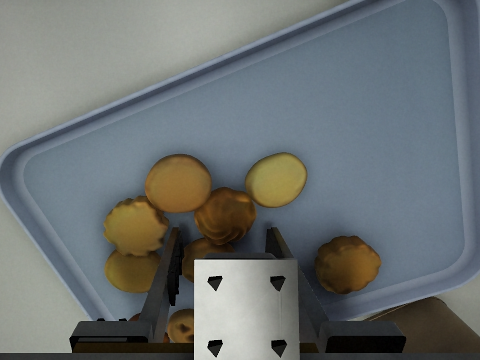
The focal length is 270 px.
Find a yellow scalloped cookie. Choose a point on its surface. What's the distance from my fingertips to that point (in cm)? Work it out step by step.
Where the fingertips would meet: pixel (224, 241), depth ≈ 17.8 cm
Yellow scalloped cookie: pixel (145, 222), depth ≈ 18.0 cm
Ahead = object depth - fingertip depth = 18.0 - 17.8 = 0.2 cm
Right of the fingertips ≈ -5.3 cm
Down from the fingertips ≈ -1.2 cm
Total distance = √(ahead² + right² + down²) = √(0.2² + (-5.3)² + (-1.2)²) = 5.4 cm
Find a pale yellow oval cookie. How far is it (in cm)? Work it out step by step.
Location: (262, 187)
Edge pixels: (254, 201), (298, 158)
Size in pixels = √((298 - 254)² + (201 - 158)²) = 62 px
Real size ≈ 4.1 cm
Distance from the camera = focal length · real size / size in pixels = 270 · 4.1 / 62 = 17.9 cm
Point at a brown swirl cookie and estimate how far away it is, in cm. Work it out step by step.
Location: (226, 225)
Edge pixels: (203, 235), (248, 195)
Size in pixels = √((248 - 203)² + (235 - 195)²) = 60 px
Real size ≈ 4.3 cm
Distance from the camera = focal length · real size / size in pixels = 270 · 4.3 / 60 = 19.4 cm
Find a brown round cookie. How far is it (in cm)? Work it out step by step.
Location: (182, 182)
Edge pixels: (145, 183), (212, 183)
Size in pixels = 212 - 145 = 67 px
Real size ≈ 4.4 cm
Distance from the camera = focal length · real size / size in pixels = 270 · 4.4 / 67 = 17.7 cm
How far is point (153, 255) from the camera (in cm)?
19.8
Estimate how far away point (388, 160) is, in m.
0.181
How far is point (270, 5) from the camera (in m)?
0.154
